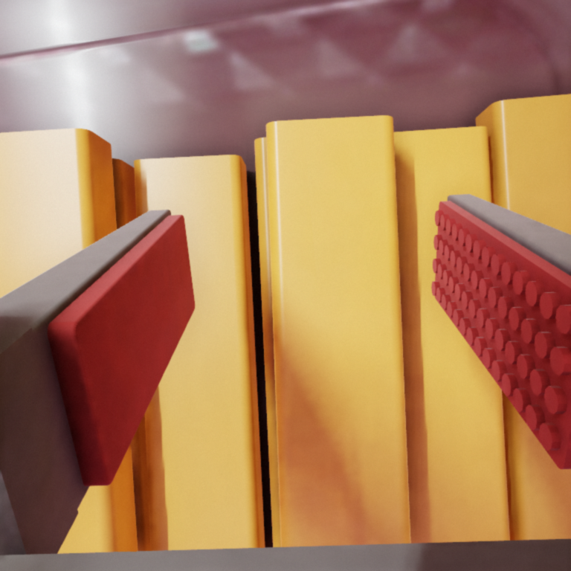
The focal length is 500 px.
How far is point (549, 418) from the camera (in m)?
0.060
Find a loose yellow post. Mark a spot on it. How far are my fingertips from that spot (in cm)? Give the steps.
Where the fingertips would meet: pixel (309, 255), depth: about 10.8 cm
Loose yellow post: pixel (352, 380), depth: about 12.2 cm
Forward = object depth - fingertip depth = 12.2 - 10.8 = 1.4 cm
Right of the fingertips: about 1.1 cm
Down from the fingertips: about 3.0 cm
Total distance = sqrt(forward^2 + right^2 + down^2) = sqrt(1.4^2 + 1.1^2 + 3.0^2) = 3.5 cm
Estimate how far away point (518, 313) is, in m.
0.065
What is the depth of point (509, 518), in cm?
15.0
